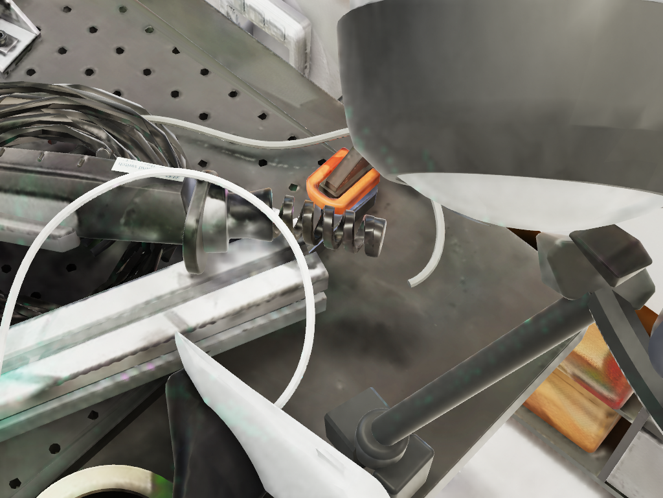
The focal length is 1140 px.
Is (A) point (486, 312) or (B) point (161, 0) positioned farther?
(B) point (161, 0)

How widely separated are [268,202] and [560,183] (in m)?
0.34

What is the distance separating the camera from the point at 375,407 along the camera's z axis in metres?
0.57

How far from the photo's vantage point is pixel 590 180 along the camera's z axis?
0.25 metres

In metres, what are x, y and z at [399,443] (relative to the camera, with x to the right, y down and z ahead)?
(0.033, 0.093, 0.543)

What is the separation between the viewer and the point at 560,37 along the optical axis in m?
0.23

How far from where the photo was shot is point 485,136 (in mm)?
244

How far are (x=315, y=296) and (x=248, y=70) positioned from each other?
7.54 inches

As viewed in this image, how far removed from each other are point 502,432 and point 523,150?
1.17 meters

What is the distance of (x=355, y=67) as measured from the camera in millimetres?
267

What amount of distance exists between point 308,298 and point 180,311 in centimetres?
6.9

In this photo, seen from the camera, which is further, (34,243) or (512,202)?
(34,243)

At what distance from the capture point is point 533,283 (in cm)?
65.9

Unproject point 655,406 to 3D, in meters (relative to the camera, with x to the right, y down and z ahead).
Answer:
(0.116, 0.056, 0.405)

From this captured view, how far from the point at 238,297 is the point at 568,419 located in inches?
30.53

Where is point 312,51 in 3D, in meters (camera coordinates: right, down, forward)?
(-0.019, -0.195, 1.125)

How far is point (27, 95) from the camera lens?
65.9cm

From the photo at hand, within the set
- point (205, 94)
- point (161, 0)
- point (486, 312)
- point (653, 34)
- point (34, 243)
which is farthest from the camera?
point (161, 0)

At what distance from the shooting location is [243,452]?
55.3cm

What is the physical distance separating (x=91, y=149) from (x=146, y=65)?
0.08m

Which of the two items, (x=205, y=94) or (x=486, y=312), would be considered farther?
(x=205, y=94)

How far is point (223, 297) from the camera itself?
583 millimetres

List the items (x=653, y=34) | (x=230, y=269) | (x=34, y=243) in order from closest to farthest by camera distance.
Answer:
(x=653, y=34), (x=34, y=243), (x=230, y=269)
